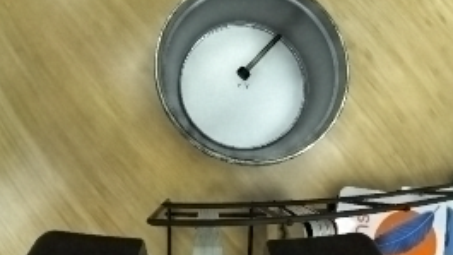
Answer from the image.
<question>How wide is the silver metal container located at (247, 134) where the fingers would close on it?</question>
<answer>115 millimetres</answer>
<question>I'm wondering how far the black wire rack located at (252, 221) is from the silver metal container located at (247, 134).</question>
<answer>96 millimetres</answer>
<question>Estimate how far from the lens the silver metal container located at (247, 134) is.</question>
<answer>225 millimetres</answer>
